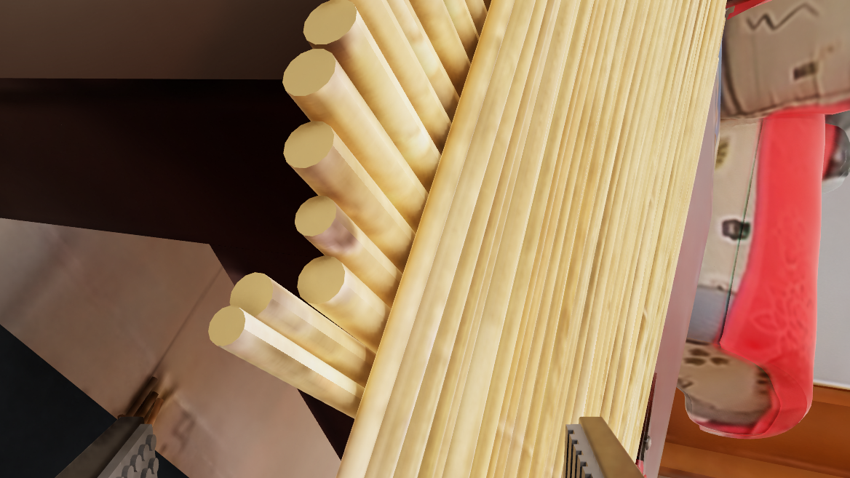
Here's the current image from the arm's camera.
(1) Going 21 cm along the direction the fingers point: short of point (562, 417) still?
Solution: No.
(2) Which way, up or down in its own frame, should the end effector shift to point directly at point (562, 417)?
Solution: Down.
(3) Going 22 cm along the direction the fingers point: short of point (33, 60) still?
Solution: No.
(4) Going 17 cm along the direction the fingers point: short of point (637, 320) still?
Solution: Yes.
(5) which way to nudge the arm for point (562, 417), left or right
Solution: Right.
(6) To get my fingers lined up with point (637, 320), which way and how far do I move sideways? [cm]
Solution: Right 12.8 cm.
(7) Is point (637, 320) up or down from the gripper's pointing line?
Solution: Down.
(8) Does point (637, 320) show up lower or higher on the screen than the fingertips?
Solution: Higher.
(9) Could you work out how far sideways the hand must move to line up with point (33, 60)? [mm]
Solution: Left 112 mm.
